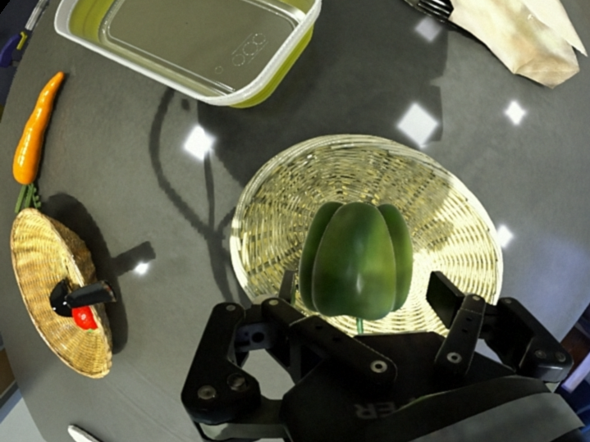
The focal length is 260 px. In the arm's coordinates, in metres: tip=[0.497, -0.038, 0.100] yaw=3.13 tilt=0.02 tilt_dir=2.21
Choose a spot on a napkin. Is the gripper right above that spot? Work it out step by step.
Napkin: pixel (500, 14)
Going straight down, the gripper lands at: (350, 249)
Offset right in the picture ≈ 0.148 m
Offset up in the picture ≈ 0.246 m
Picture right, in the arm's axes = (cos(yaw), sin(yaw)) = (cos(3.13), sin(3.13)) = (-1.000, 0.012)
Picture up, in the arm's axes = (-sin(yaw), cos(yaw)) = (-0.012, -1.000)
Move = offset right · picture right + offset up · picture up = 0.148 · (-1.000, 0.012) + 0.246 · (-0.012, -1.000) = (-0.151, -0.244) m
Target = tip + move = (0.497, -0.038) + (-0.151, -0.244) = (0.346, -0.282) m
Distance to move = √((-0.151)² + (-0.244)²) = 0.287 m
Lined up (within 0.02 m)? 0.287 ≥ 0.02, so no
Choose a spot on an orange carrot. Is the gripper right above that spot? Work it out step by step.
Orange carrot: pixel (24, 172)
Going straight down, the gripper lands at: (350, 249)
Offset right in the picture ≈ -0.370 m
Offset up in the picture ≈ 0.084 m
Picture right, in the arm's axes = (cos(yaw), sin(yaw)) = (cos(3.13), sin(3.13)) = (-1.000, 0.012)
Picture up, in the arm's axes = (-sin(yaw), cos(yaw)) = (-0.012, -1.000)
Move = offset right · picture right + offset up · picture up = -0.370 · (-1.000, 0.012) + 0.084 · (-0.012, -1.000) = (0.369, -0.088) m
Target = tip + move = (0.497, -0.038) + (0.369, -0.088) = (0.866, -0.126) m
Distance to move = √(0.369² + (-0.088)²) = 0.379 m
Lined up (within 0.02 m)? 0.379 ≥ 0.02, so no
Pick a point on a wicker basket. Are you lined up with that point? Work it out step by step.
Wicker basket: pixel (34, 248)
Going straight down, the gripper lands at: (350, 249)
Offset right in the picture ≈ -0.377 m
Offset up in the picture ≈ -0.010 m
Picture right, in the arm's axes = (cos(yaw), sin(yaw)) = (cos(3.13), sin(3.13)) = (-1.000, 0.012)
Picture up, in the arm's axes = (-sin(yaw), cos(yaw)) = (-0.012, -1.000)
Move = offset right · picture right + offset up · picture up = -0.377 · (-1.000, 0.012) + (-0.010) · (-0.012, -1.000) = (0.377, 0.005) m
Target = tip + move = (0.497, -0.038) + (0.377, 0.005) = (0.874, -0.033) m
Distance to move = √(0.377² + 0.005²) = 0.377 m
Lined up (within 0.02 m)? 0.377 ≥ 0.02, so no
